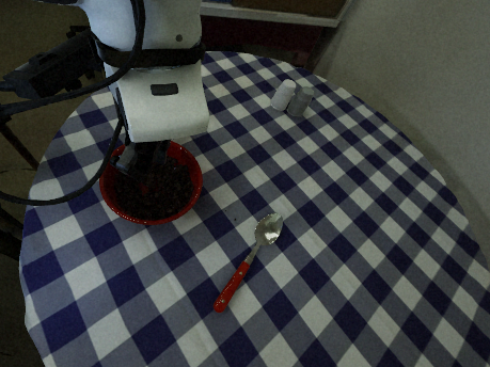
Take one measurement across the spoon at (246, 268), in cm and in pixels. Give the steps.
Actual span: about 18.6 cm
Edges: (223, 311), (277, 213)
Apparent span = sqrt((277 - 223)^2 + (311 - 213)^2) = 112 px
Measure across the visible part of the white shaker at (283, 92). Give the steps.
Actual span: about 7.7 cm
Edges: (275, 109), (290, 80)
Apparent span = sqrt((290 - 275)^2 + (109 - 80)^2) = 33 px
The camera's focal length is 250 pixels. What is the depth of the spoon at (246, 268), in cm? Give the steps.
Depth = focal length * actual span / apparent span = 250 * 18.6 / 112 = 41.5 cm
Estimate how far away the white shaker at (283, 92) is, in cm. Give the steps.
Depth = focal length * actual span / apparent span = 250 * 7.7 / 33 = 58.3 cm
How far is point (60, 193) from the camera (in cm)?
41.2
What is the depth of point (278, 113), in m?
0.62
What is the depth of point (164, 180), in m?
0.45
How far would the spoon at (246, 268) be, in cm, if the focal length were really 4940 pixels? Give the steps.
Depth = focal length * actual span / apparent span = 4940 * 18.6 / 112 = 820.4 cm
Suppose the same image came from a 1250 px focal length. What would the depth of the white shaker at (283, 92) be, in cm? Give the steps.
Depth = focal length * actual span / apparent span = 1250 * 7.7 / 33 = 291.7 cm
